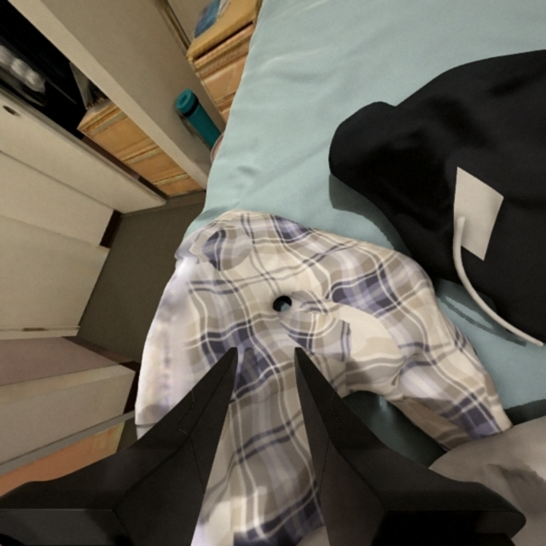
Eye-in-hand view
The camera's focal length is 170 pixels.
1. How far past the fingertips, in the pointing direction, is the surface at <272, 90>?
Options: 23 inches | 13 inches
13 inches
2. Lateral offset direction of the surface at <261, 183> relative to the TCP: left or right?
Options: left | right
left
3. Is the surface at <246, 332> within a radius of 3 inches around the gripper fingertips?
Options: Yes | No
Yes
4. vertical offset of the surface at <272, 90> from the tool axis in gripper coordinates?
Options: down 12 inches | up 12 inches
up 12 inches
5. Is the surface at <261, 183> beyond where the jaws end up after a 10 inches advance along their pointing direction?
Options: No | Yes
No
